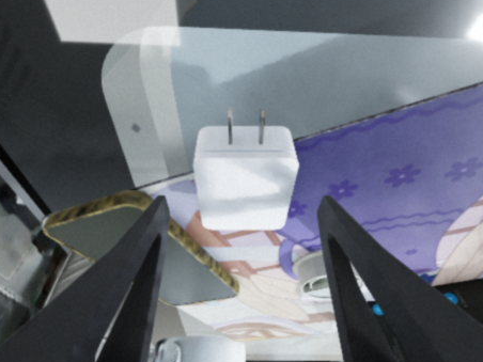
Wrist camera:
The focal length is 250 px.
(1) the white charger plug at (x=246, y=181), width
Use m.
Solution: Approximately 0.044m.
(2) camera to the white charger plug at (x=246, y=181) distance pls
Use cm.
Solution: Approximately 11.1cm.
